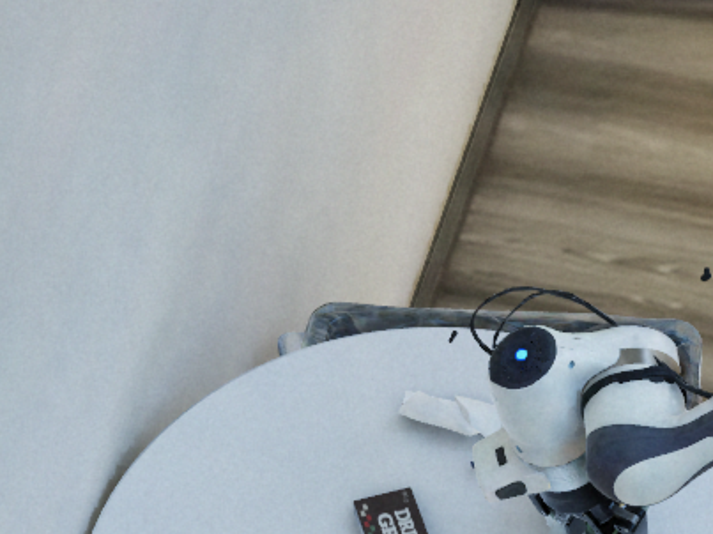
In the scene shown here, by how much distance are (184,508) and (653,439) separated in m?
0.699

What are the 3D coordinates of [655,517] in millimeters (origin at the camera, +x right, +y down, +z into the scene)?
(324, 271, 3115)

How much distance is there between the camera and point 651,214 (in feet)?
15.985

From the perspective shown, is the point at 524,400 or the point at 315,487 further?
the point at 315,487

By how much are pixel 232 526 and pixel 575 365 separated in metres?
0.587

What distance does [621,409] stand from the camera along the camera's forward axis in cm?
266.4

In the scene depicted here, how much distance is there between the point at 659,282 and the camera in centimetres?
476.7

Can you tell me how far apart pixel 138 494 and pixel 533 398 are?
0.638m

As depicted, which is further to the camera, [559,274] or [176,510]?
[559,274]

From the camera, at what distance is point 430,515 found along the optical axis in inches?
123.23

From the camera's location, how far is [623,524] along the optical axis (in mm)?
2854

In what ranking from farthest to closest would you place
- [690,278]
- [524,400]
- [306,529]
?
[690,278] > [306,529] > [524,400]

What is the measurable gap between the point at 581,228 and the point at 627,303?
18.4 centimetres

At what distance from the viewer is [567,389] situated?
2.702 m

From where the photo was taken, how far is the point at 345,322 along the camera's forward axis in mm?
3727

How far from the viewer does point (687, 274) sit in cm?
477.5

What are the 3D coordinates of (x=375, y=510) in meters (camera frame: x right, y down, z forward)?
(0.021, 0.262, 3.112)
